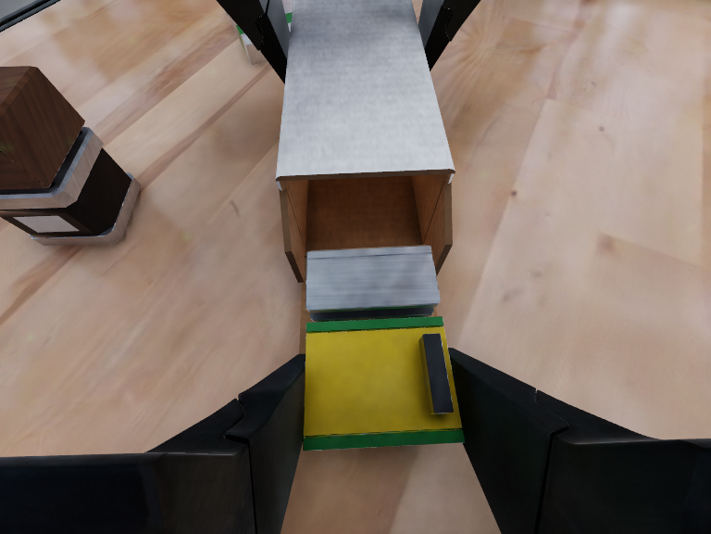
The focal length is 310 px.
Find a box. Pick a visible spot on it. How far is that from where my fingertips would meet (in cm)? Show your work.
Where the fingertips would meet: pixel (374, 367), depth ≈ 10.7 cm
Box: pixel (408, 386), depth ≈ 8.7 cm
Ahead = object depth − fingertip depth = 8.7 − 10.7 = -2.0 cm
Right of the fingertips ≈ 0.8 cm
Down from the fingertips ≈ -0.1 cm
Straight-line distance = √(ahead² + right² + down²) = √((-2.0)² + 0.8² + (-0.1)²) = 2.2 cm
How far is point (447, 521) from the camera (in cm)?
10.7
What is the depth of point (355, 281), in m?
0.099
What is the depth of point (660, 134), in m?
0.192
